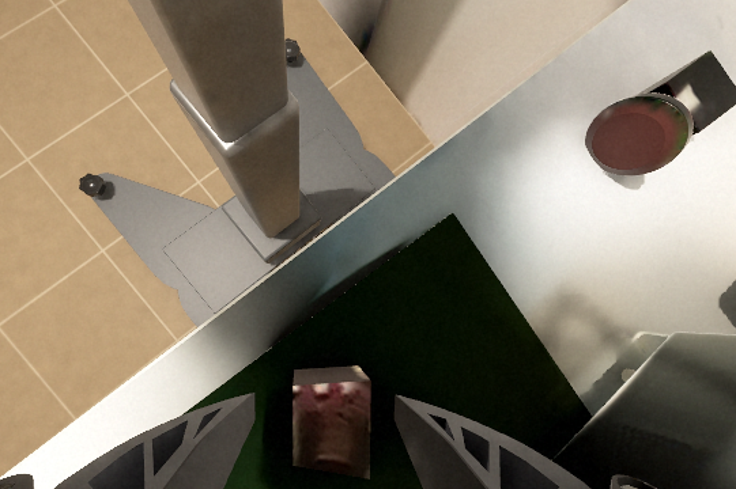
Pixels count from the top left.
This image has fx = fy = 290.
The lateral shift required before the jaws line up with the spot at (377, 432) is 1 inch to the right.
